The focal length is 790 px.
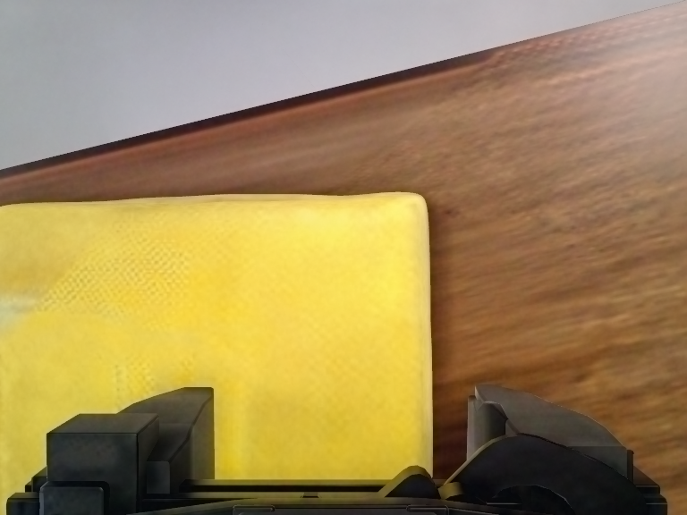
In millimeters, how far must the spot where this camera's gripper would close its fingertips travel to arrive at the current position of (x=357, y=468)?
10

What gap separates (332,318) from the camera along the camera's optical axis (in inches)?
6.76

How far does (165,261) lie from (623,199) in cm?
10.2

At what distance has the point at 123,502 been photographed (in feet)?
0.37

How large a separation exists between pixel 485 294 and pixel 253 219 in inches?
2.12

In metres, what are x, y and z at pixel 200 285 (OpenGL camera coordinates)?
(-0.032, -0.006, -0.175)

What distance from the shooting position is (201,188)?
18.1 centimetres

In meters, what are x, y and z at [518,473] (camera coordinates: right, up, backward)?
(0.024, -0.030, -0.110)

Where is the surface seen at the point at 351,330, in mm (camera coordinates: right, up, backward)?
(2, -16, -171)

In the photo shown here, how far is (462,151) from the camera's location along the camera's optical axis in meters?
0.17

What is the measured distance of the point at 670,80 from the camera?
169mm

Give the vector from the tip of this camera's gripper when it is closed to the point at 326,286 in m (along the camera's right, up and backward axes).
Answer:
(-0.003, 0.034, -0.007)

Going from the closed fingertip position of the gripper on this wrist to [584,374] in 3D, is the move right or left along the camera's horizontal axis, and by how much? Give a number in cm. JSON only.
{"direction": "right", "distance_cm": 5.3}

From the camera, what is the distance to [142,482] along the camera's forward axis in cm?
11.7

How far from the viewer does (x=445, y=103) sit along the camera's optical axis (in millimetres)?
174

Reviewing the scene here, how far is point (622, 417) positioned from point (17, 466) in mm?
137

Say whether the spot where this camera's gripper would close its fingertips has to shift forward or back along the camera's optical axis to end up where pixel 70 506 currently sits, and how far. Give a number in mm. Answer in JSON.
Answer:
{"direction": "back", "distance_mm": 53}

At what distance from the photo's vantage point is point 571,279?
0.566 ft

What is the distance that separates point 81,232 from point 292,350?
0.180 feet

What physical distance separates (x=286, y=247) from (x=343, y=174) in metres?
0.02

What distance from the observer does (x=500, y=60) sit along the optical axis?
0.568ft

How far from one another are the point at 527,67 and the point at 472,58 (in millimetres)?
12
